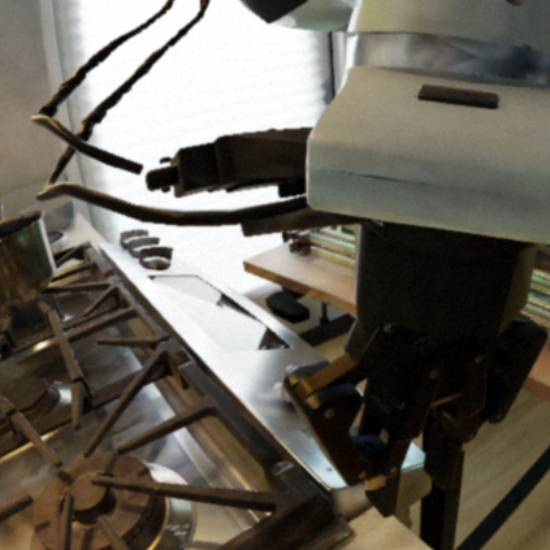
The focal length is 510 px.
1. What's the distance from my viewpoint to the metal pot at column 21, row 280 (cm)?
Depth: 68.6 cm.
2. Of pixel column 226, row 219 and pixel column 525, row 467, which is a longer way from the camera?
Pixel column 525, row 467 is further.
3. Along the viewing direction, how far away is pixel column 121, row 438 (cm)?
Looks like 50.4 cm.
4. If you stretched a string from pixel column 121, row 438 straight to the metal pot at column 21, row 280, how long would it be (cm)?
approx 32.3 cm
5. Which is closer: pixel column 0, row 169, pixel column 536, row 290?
Closer: pixel column 536, row 290
